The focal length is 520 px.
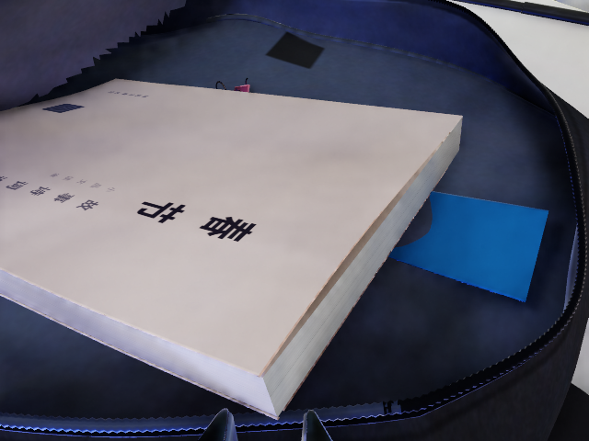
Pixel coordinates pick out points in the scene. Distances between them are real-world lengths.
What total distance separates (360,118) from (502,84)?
0.110 meters

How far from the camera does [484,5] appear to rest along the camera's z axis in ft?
1.261

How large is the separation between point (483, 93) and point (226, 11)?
19.0 centimetres

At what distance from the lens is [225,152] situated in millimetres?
197

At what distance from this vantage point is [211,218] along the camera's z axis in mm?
153

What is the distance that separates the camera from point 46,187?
177mm

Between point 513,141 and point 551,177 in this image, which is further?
point 513,141

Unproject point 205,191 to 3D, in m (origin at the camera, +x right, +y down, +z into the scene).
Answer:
(-0.029, -0.009, 0.168)

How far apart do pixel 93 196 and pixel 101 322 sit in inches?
2.18

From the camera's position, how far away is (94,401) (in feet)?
0.548

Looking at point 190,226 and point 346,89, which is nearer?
point 190,226

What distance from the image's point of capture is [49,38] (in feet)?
0.819

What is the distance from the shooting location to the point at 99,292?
0.424 feet

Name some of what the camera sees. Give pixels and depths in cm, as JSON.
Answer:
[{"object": "book", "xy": [260, 242], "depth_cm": 14.0}]

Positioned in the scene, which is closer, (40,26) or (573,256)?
(573,256)

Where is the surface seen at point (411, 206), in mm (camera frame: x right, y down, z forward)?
(40, -5, 178)

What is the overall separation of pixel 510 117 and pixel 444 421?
18.9cm

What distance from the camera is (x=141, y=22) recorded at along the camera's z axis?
0.951 ft
